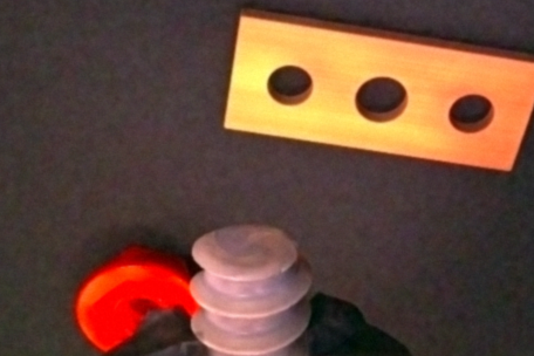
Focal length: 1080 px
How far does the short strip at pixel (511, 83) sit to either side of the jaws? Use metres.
Right 0.054 metres.
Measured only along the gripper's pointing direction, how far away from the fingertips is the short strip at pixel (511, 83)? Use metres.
Around 0.129 metres.
